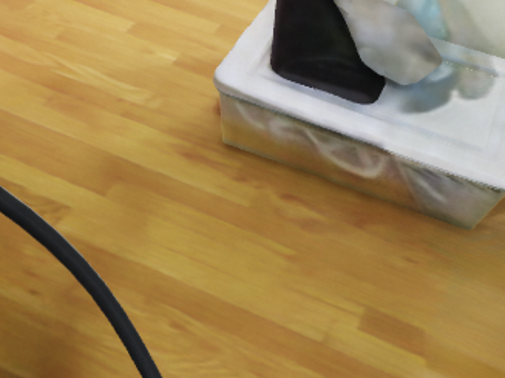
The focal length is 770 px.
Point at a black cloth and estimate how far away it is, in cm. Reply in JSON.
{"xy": [325, 39], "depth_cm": 146.8}
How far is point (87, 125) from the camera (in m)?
1.501
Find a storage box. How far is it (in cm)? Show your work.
Location: (376, 175)
Edges: (220, 117), (490, 210)
Span in the image = √((490 - 220)² + (210 - 117)²) = 286 px
Actual span ≈ 50.7 cm
Distance = focal length · actual span / span in the image = 770 · 50.7 / 286 = 136.5 cm
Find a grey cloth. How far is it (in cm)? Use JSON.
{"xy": [388, 47], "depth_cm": 147.3}
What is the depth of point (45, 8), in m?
1.793
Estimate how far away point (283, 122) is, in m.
1.387
